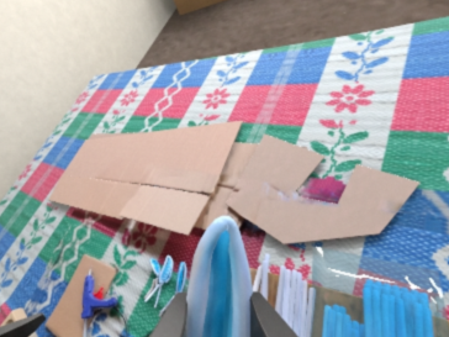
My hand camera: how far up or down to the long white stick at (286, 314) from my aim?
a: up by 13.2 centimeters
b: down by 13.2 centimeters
b: down by 13.2 centimeters
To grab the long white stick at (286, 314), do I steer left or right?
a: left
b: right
b: right
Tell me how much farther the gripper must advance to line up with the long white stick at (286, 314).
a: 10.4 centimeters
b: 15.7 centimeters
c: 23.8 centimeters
a: 10.4 centimeters
